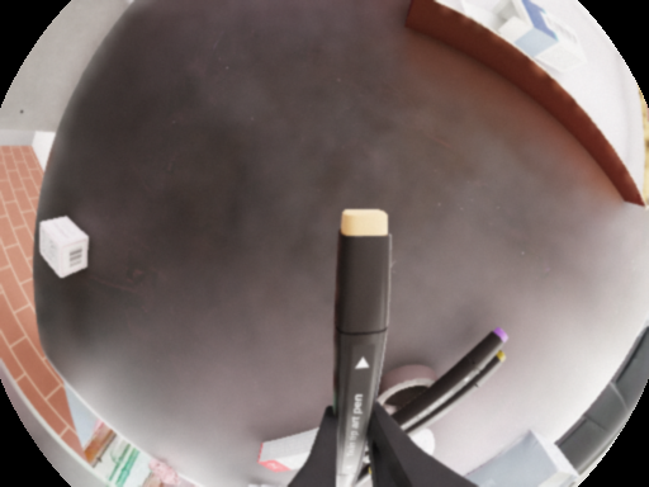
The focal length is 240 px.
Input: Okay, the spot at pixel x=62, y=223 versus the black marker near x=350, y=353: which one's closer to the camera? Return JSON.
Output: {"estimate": "black marker near x=350, y=353"}
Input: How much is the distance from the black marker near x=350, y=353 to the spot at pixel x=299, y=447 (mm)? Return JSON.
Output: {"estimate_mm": 184}
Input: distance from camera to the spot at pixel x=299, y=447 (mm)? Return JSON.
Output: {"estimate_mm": 160}
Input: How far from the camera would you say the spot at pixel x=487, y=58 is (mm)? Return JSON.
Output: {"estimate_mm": 99}
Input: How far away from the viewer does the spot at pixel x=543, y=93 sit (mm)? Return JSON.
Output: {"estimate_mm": 95}
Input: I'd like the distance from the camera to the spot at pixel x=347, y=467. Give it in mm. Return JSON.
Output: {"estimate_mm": 76}
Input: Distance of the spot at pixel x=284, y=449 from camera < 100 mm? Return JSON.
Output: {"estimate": false}
